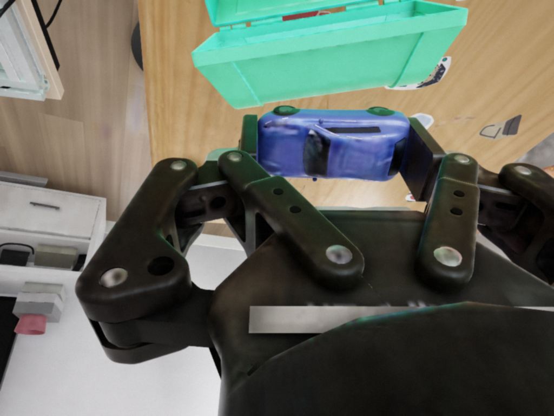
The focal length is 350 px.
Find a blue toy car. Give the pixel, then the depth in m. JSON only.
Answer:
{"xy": [320, 149], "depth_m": 0.149}

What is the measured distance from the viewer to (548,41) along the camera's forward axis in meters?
0.334

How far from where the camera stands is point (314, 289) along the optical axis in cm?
7.7

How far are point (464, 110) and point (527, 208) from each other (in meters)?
0.331

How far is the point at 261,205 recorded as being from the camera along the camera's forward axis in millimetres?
94

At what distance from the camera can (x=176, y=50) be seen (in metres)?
0.322

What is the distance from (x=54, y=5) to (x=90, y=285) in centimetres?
148.8

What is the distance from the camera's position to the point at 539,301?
7.7cm

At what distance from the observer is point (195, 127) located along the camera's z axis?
0.409m

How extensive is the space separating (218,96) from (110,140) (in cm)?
159.5

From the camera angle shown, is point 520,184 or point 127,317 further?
point 520,184

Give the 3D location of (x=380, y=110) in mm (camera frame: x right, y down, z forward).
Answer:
(45, -42, 152)

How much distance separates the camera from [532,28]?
0.322 m

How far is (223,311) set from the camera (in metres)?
0.073

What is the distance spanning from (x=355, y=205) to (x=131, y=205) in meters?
0.518

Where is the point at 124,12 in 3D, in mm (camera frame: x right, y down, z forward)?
(-528, -677, 1210)

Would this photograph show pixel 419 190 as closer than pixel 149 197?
No
